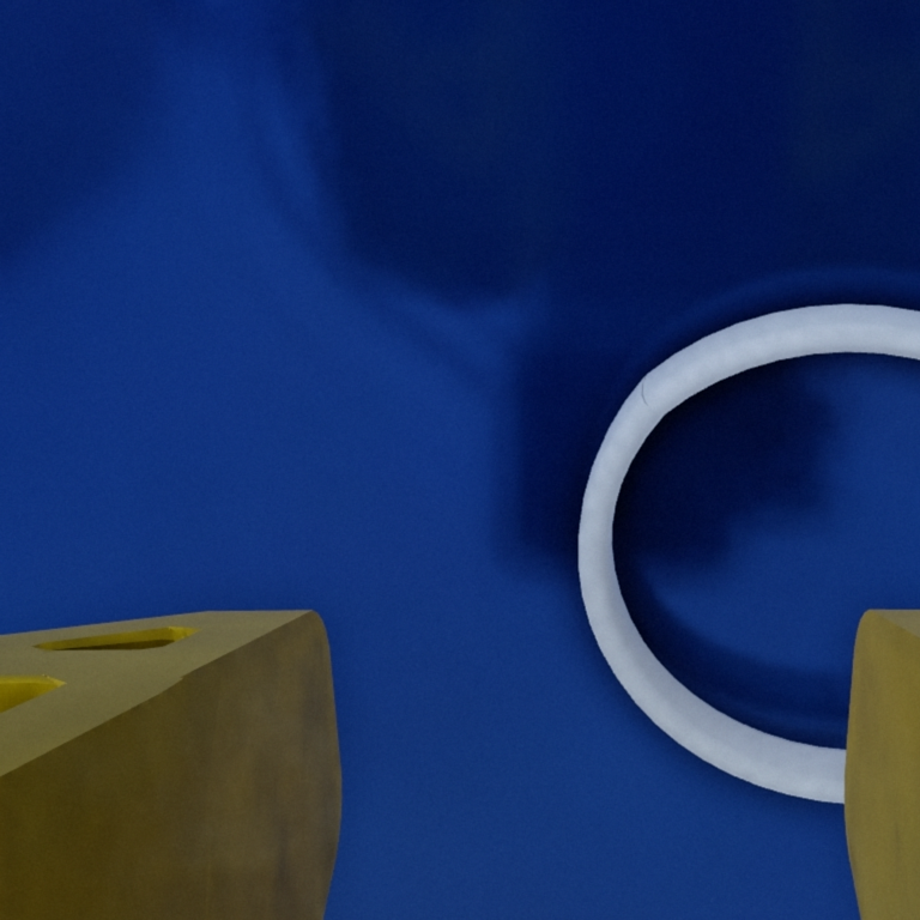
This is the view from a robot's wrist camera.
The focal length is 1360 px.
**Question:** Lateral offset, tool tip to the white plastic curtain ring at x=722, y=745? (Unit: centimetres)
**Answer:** 1 centimeter to the right.

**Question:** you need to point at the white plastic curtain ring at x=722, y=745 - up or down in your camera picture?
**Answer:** Down.

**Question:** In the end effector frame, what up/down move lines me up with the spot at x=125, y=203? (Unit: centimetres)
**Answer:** 2 centimeters up.

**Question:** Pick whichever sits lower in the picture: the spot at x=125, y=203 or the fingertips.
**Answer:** In the picture, the fingertips appear lower than the spot at x=125, y=203.

